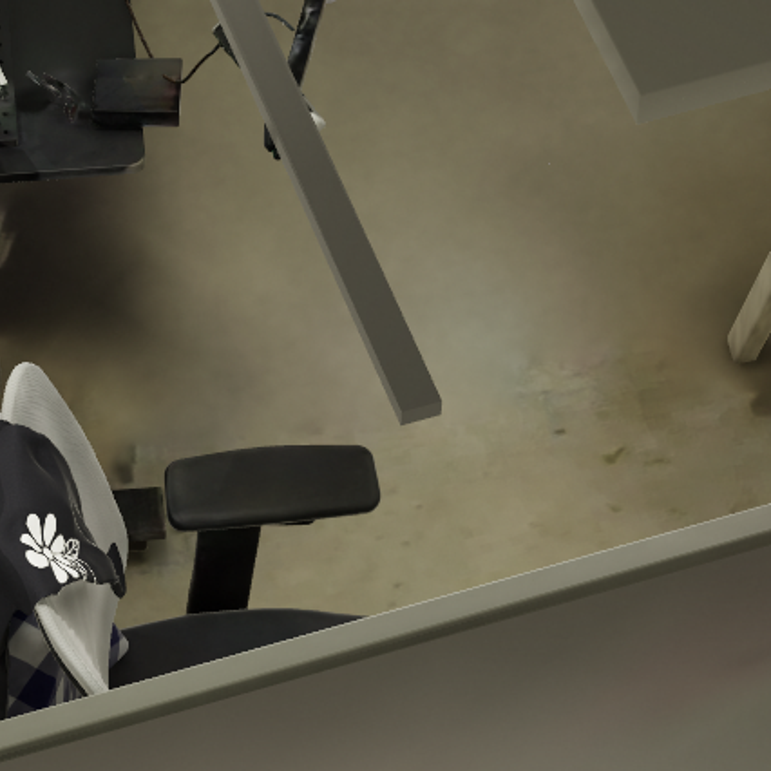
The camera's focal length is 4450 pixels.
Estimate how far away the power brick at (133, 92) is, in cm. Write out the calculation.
Physical span ≈ 9.5 cm
Edges: (94, 92), (180, 92)
Span in the image = 180 − 94 = 86 px
Distance from the camera = focal length × physical span ÷ span in the image = 4450 × 9.5 ÷ 86 = 491.6 cm
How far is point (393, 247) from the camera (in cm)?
594.4
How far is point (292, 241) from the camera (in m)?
5.953
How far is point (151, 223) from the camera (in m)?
5.975
